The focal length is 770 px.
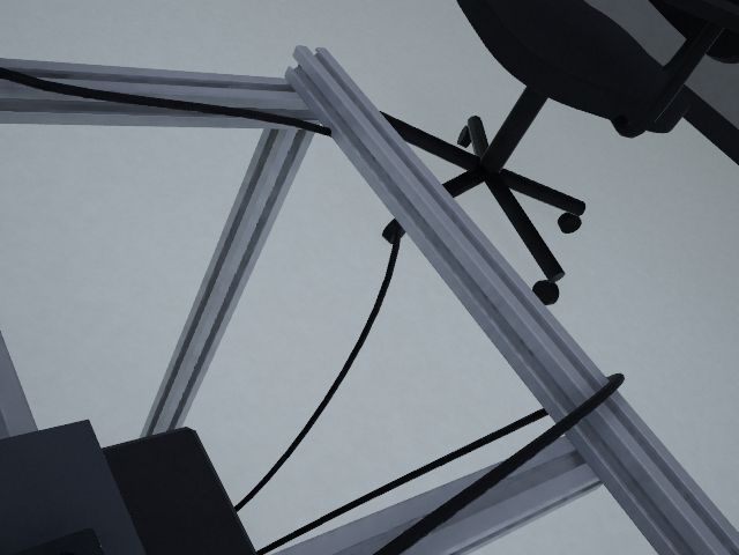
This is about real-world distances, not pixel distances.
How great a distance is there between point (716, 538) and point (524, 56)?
4.018 ft

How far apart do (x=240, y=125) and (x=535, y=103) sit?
136.0cm

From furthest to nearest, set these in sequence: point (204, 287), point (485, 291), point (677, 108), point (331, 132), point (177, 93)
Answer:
point (677, 108) → point (204, 287) → point (331, 132) → point (177, 93) → point (485, 291)

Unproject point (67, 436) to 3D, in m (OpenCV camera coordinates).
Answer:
(-0.073, 0.038, 0.186)

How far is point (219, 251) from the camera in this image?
0.492 meters

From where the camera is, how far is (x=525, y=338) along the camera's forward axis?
31.3cm

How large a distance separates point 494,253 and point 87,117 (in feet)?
0.631

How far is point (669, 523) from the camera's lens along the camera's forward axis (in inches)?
11.04

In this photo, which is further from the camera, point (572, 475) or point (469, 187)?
point (469, 187)

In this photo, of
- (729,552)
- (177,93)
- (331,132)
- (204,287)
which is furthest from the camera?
(204,287)

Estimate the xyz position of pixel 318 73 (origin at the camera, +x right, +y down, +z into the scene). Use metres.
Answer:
(-0.026, -0.105, 0.397)

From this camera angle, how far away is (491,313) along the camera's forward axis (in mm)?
332

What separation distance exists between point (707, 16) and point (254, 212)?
41.44 inches

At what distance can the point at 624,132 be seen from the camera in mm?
1431

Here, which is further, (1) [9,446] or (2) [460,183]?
(2) [460,183]

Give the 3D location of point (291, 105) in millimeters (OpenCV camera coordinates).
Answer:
(-41, -91, 410)

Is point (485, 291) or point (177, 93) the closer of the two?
point (485, 291)

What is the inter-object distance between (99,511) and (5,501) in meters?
0.020

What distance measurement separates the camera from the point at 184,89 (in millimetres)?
369

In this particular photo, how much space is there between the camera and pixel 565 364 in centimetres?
30.3

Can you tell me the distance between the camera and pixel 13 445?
0.585 ft

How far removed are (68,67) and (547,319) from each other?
23.6cm

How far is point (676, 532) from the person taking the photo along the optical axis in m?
0.279
